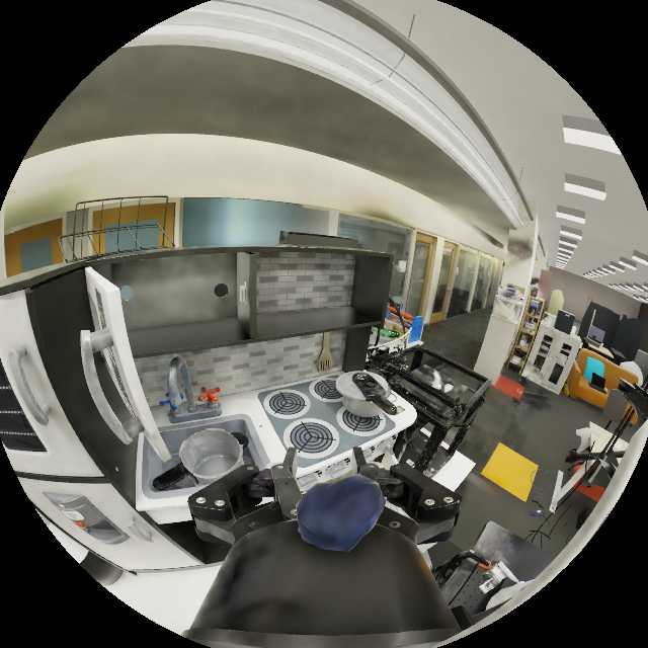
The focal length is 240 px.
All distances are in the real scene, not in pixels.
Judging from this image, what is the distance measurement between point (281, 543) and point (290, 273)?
1.724 ft

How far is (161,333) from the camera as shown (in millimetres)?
385

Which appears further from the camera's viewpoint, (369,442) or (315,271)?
(315,271)

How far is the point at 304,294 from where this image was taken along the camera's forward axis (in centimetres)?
57.2

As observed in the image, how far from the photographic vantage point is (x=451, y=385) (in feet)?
2.625

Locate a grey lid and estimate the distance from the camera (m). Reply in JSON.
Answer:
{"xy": [361, 387], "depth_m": 0.521}

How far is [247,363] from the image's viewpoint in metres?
0.557

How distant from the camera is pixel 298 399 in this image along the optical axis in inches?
22.72

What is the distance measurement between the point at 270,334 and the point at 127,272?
32.7 centimetres

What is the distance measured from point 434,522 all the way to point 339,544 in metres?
0.074

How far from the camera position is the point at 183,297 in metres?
0.429

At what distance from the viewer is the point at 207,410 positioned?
1.509 ft

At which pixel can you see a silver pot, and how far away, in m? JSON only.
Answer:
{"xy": [370, 411], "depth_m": 0.514}

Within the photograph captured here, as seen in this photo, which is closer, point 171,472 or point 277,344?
point 171,472

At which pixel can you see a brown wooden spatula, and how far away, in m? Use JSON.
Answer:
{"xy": [324, 362], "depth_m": 0.663}

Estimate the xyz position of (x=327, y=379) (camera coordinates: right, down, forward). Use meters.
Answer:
(0.010, 0.161, 0.677)

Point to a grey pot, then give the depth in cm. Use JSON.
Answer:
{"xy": [213, 453], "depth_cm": 43.9}

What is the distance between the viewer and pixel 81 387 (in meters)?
0.185

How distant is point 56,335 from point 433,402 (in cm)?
93.1

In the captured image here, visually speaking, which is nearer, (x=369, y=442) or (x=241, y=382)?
(x=369, y=442)

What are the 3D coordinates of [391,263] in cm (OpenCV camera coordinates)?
(15.3, -13.7, 51.1)
